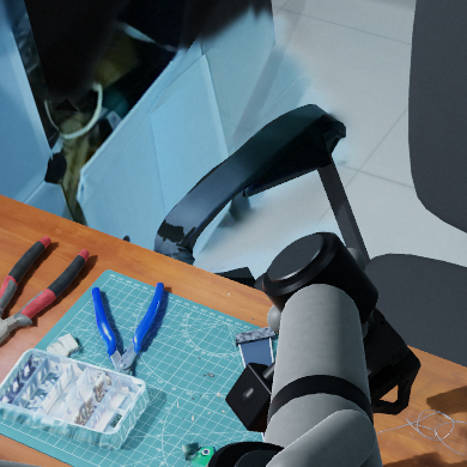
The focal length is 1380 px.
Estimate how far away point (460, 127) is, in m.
1.739
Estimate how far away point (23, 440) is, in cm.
125.6
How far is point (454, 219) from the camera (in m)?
1.828
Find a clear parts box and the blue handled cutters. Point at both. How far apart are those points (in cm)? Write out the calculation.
Clear parts box: at (52, 402), depth ~ 127.0 cm
Blue handled cutters: at (120, 362), depth ~ 130.6 cm
Difference in the image plane ~ 6.8 cm
Depth difference = 130.6 - 127.0 = 3.6 cm
Distance = sqrt(difference in the image plane**2 + depth difference**2) = sqrt(6.8**2 + 3.6**2) = 7.7 cm
